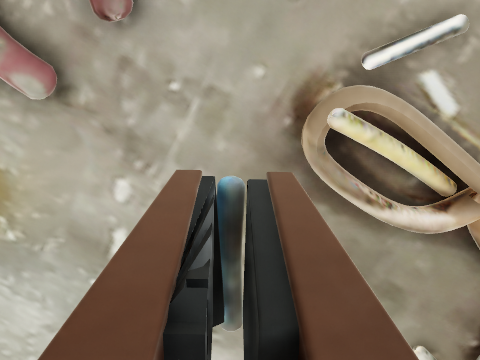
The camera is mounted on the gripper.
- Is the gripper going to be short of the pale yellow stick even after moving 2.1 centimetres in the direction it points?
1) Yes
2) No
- 1
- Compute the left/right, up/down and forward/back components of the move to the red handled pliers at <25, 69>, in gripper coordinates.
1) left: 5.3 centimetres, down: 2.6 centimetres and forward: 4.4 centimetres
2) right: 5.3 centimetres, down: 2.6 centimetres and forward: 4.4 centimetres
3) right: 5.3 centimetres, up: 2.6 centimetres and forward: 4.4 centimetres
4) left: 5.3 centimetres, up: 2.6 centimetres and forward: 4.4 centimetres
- 4
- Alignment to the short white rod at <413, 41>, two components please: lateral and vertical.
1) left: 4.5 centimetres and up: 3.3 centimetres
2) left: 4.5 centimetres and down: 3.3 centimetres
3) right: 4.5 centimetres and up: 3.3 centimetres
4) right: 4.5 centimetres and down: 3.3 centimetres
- 3
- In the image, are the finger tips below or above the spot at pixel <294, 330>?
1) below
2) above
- 2
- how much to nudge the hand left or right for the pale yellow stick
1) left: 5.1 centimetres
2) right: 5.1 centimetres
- 2
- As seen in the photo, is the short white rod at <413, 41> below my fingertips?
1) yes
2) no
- 2
